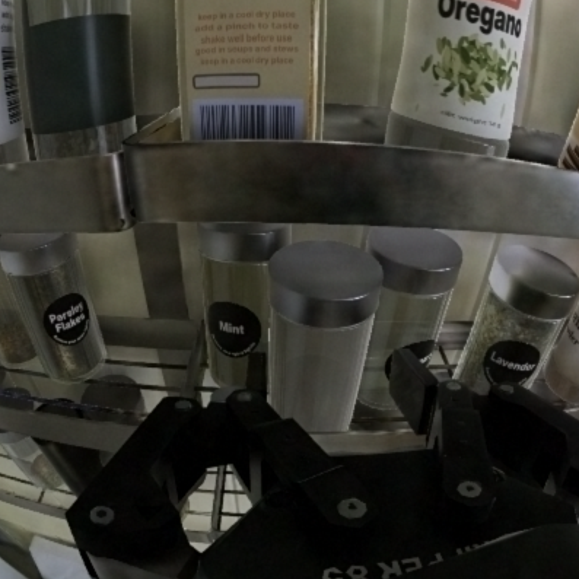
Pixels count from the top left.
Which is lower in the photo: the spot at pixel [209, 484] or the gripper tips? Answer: the spot at pixel [209, 484]
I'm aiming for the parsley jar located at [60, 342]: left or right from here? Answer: left
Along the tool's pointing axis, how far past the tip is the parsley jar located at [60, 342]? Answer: 1.1 in
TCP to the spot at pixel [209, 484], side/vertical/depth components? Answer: left 3.3 in; down 8.1 in; forward 5.9 in
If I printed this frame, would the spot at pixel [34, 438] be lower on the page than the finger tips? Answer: yes
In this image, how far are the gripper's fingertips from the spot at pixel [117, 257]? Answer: 5.4 in
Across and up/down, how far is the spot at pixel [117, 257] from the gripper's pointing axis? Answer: left 4.5 in; up 1.5 in
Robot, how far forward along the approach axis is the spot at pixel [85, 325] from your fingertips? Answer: 1.5 in
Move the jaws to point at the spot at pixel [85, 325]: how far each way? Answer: left 4.9 in; up 0.2 in
